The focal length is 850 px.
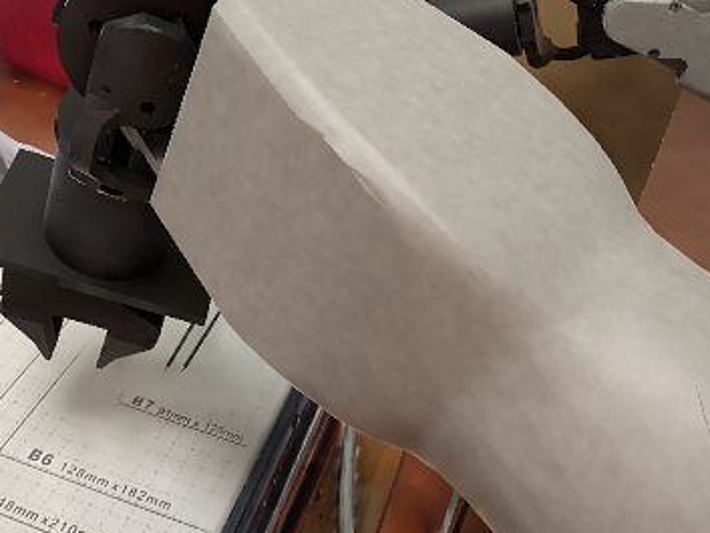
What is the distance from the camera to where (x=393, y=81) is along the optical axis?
229mm

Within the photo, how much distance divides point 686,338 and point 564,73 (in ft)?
1.634

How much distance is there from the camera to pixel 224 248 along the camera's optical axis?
0.838ft

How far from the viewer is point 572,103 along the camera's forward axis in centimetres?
68.1

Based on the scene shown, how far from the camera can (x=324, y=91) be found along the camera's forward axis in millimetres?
215

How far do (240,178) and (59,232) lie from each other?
0.137 m

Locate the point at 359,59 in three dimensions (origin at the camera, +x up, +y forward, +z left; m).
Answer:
(0.057, 0.230, -0.001)

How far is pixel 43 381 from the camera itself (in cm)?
47.0

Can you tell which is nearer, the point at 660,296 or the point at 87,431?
the point at 660,296

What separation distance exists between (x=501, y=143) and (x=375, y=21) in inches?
2.10

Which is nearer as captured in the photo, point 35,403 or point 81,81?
point 81,81

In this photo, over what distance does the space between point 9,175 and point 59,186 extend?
55 mm

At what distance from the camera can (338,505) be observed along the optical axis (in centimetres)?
48.8

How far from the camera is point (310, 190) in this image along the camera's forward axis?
22.0 centimetres

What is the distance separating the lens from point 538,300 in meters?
0.209

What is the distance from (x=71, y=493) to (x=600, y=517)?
293 millimetres

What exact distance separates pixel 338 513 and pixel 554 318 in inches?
12.08

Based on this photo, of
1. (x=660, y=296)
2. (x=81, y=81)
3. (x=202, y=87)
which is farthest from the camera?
(x=81, y=81)

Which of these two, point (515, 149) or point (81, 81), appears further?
point (81, 81)

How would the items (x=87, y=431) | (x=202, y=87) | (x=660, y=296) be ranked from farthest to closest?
1. (x=87, y=431)
2. (x=202, y=87)
3. (x=660, y=296)

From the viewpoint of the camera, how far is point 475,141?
0.744ft

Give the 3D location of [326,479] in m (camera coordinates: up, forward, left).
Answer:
(-0.122, 0.501, 0.017)

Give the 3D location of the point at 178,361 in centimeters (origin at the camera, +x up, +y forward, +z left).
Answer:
(-5.5, 49.6, 10.3)
